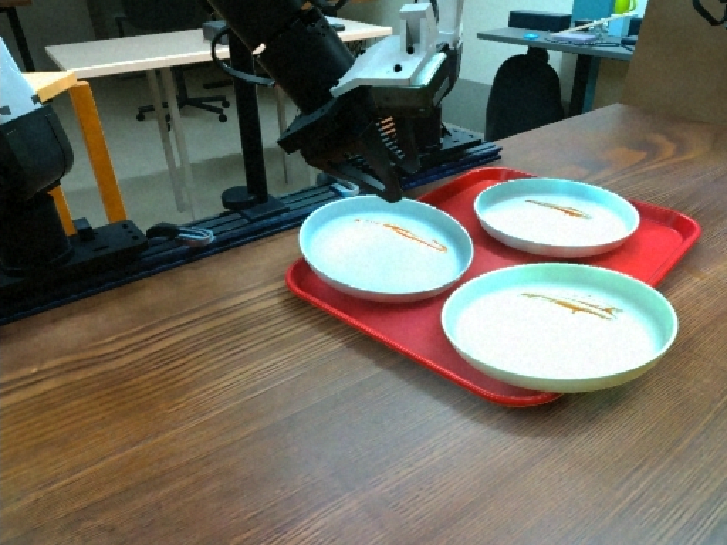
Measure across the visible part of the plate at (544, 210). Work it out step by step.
Actual span ≈ 18.0 cm
Edge pixels: (478, 217), (638, 217)
Apparent span = 638 − 478 = 160 px
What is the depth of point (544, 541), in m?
0.328
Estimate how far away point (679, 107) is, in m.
1.024
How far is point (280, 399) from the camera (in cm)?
43.5
